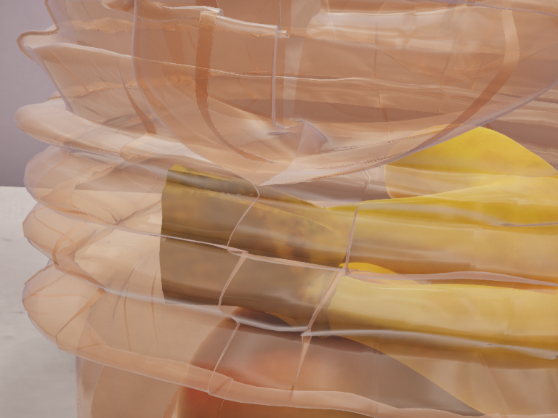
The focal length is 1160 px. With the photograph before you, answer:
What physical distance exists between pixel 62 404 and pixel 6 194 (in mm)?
371

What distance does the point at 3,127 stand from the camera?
0.839 meters

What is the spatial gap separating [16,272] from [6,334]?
0.324ft

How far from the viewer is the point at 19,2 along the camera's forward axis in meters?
0.825

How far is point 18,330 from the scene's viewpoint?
47.2cm

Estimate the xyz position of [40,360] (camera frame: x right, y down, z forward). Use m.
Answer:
(-0.090, 0.057, 0.439)

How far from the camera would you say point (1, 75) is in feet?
2.728

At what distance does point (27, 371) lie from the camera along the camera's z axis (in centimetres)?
42.6

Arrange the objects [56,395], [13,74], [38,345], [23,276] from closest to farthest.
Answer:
[56,395], [38,345], [23,276], [13,74]

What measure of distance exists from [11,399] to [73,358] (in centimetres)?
5.0

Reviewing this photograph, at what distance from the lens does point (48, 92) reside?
33.16 inches

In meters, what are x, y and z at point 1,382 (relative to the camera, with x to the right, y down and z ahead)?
(-0.098, 0.061, 0.413)

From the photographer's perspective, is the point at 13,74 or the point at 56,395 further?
the point at 13,74

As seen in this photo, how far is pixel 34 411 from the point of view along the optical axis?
1.275 ft

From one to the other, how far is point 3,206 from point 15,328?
0.247m

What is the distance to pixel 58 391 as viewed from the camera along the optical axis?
0.409m

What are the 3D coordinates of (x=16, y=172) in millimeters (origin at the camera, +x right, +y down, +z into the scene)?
(-191, -27, 848)

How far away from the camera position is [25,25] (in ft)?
2.720

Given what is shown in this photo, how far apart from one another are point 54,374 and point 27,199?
12.83 inches

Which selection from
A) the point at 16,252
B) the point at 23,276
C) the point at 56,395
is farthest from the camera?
the point at 16,252

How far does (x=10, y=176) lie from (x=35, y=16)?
0.385 feet

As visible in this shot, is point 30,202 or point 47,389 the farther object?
point 30,202

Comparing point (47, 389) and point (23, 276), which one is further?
point (23, 276)
